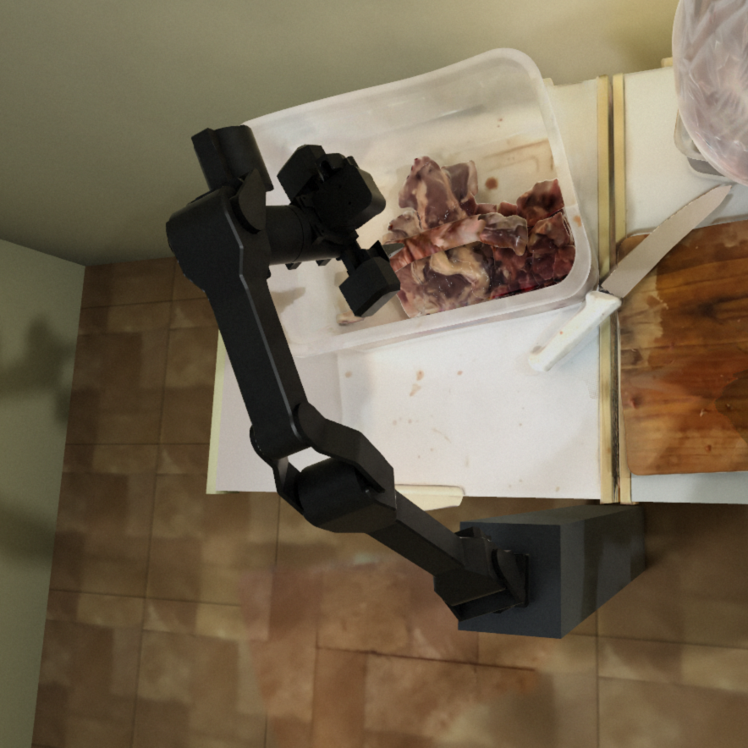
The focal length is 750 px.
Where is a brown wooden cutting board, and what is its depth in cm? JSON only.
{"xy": [704, 398], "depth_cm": 90.8}
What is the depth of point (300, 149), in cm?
78.2
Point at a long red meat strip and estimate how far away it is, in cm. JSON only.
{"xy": [475, 229], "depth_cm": 99.0}
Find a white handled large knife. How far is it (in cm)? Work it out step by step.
Position in the image: (693, 216)
Opposite edges: (533, 369), (721, 187)
Size in the image = sqrt((721 - 533)^2 + (369 - 187)^2) = 262 px
Physical size: about 33.2 cm
Depth = focal length * physical size / size in the image = 750 * 33.2 / 262 = 95.0 cm
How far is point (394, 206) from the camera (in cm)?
113.2
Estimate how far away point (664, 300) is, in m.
0.94
